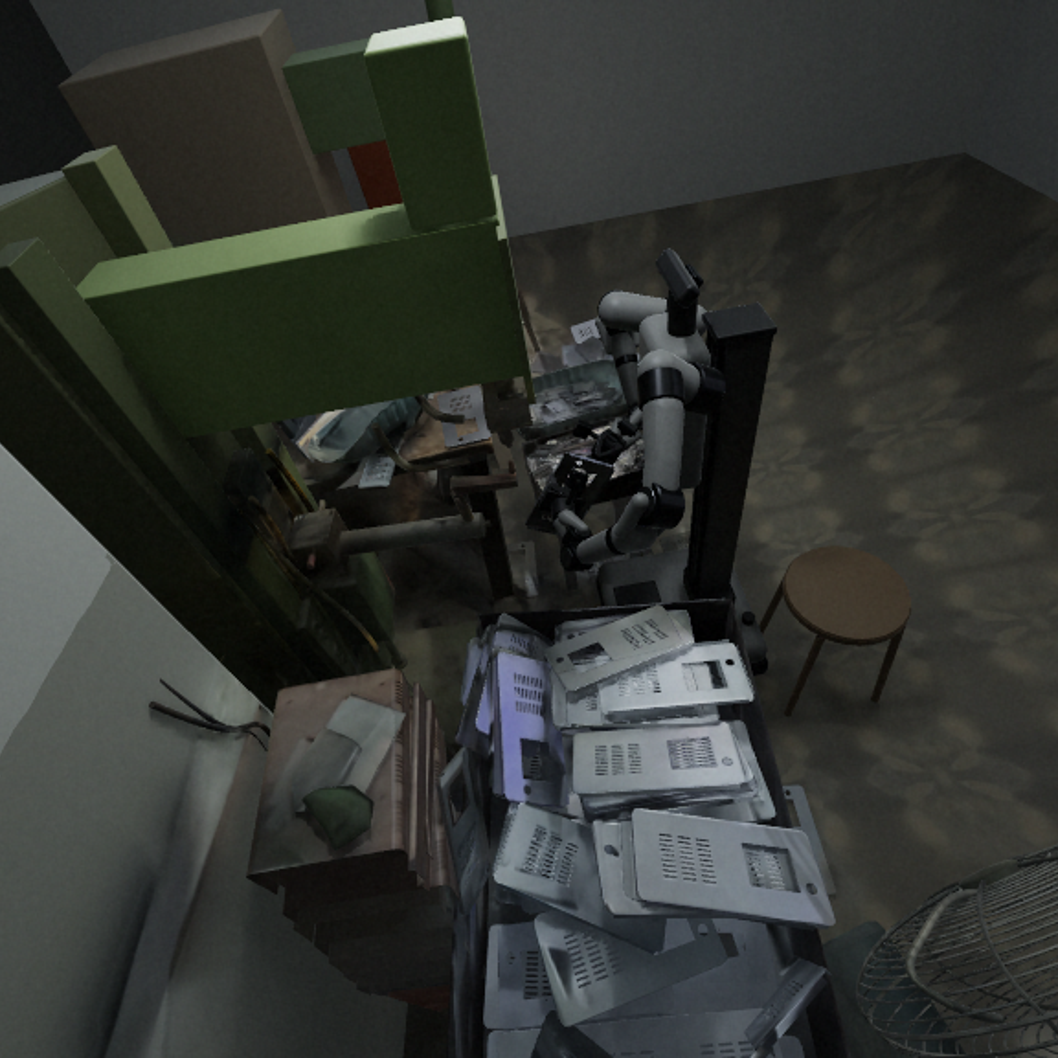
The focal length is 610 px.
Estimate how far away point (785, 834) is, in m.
0.94
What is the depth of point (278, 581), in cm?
139.5
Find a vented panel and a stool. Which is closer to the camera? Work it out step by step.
Vented panel: pixel (649, 869), depth ≈ 87.0 cm
Stool: pixel (838, 594), depth ≈ 170.2 cm
Depths: 87.0 < 170.2
Closer to the camera: vented panel
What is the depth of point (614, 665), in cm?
117.8
